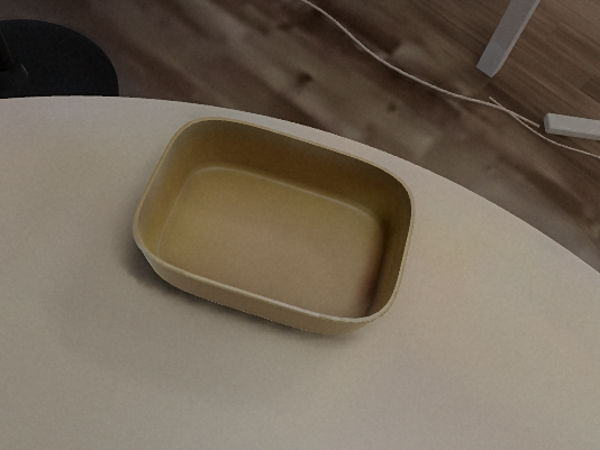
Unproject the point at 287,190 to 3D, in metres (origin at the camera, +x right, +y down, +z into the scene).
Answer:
(-0.009, -0.025, 0.449)

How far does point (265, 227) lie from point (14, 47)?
115.6cm

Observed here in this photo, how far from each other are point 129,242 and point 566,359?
306 mm

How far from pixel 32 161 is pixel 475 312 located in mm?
327

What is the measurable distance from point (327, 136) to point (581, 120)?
4.076ft

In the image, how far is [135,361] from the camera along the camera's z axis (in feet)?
1.244

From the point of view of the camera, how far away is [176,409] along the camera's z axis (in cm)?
36.9

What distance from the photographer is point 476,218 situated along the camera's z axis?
1.513 feet

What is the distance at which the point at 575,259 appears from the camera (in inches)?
17.91

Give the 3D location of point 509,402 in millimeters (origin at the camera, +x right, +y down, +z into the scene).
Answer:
(136, 115, 396)

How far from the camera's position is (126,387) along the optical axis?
371 mm

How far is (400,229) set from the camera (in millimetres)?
413

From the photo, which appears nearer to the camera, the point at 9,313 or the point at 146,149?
the point at 9,313

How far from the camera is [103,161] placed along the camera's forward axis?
0.444 metres

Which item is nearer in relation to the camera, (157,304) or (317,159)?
(157,304)

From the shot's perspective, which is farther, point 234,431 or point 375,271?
point 375,271

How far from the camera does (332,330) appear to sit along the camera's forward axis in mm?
383

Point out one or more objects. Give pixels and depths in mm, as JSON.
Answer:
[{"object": "yellow shallow dish", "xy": [314, 265], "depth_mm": 423}]
